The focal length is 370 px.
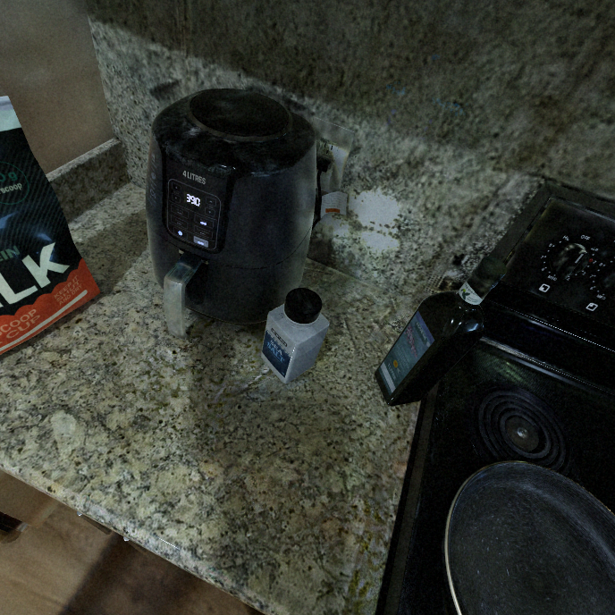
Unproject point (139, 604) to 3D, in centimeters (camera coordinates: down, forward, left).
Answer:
(90.9, 108.5, 51.5)

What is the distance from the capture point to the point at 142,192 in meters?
0.887

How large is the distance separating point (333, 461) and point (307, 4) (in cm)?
66.5

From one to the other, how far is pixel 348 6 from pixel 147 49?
1.212 ft

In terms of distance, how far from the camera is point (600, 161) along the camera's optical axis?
0.528 metres

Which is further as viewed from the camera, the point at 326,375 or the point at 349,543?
the point at 326,375

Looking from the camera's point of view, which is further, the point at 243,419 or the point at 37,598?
the point at 37,598

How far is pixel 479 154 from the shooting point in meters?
0.577

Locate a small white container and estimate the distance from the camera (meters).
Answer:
(285, 340), 0.552 meters

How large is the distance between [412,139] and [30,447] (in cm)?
72.3

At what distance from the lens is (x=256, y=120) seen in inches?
19.89

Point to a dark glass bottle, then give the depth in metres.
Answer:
(460, 320), 0.479 metres

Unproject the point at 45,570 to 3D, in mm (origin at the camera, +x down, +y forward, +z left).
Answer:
(813, 1092, 810)

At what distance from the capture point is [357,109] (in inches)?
23.59

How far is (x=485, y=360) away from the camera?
2.245 ft

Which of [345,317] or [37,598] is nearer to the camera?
[345,317]

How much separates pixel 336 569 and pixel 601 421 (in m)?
0.523

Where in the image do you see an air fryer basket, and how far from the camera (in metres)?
[196, 286], 0.622 metres

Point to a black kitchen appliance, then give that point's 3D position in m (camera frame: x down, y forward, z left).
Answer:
(247, 171), at (-0.168, 0.460, 0.075)

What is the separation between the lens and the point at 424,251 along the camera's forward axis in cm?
72.5

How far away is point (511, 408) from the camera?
0.643 meters
